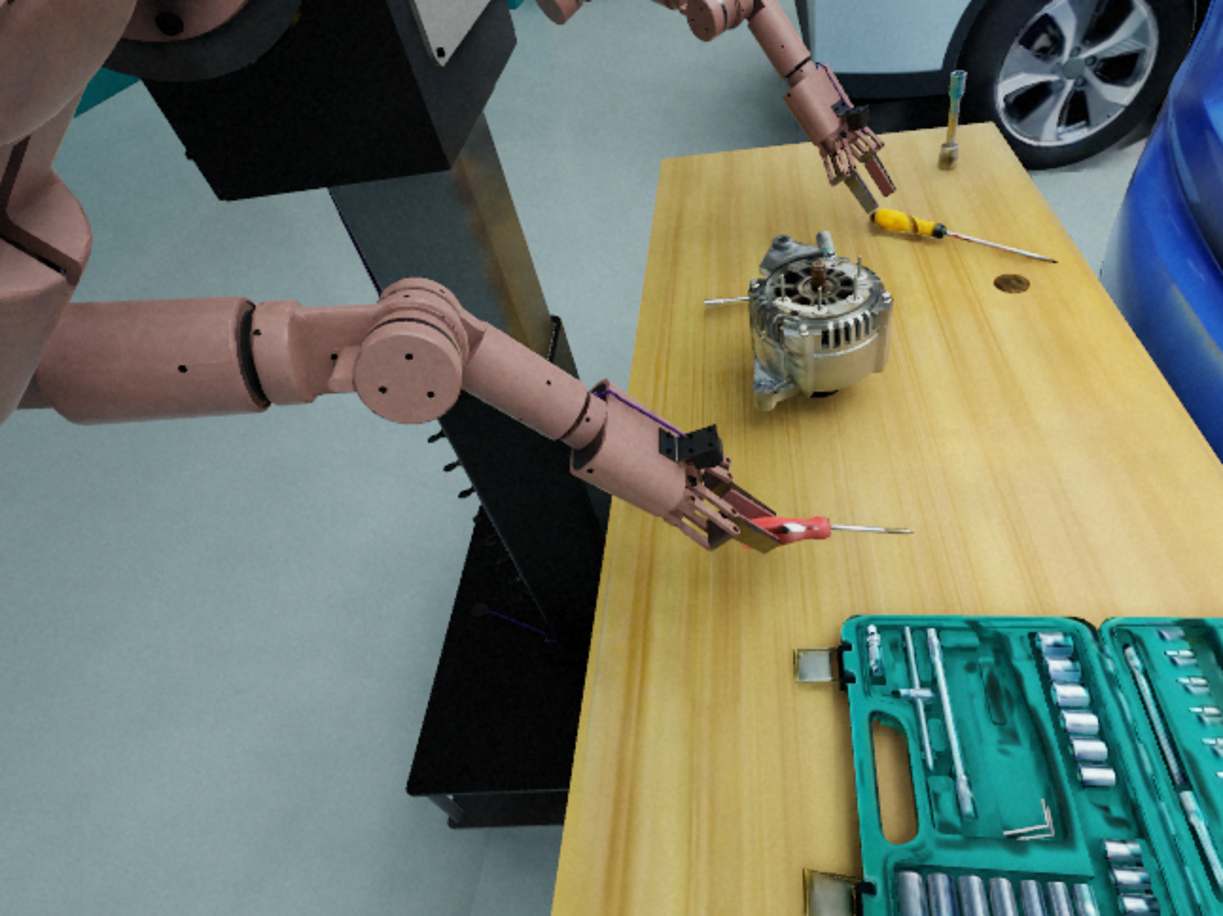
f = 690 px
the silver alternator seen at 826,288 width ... 15 cm.
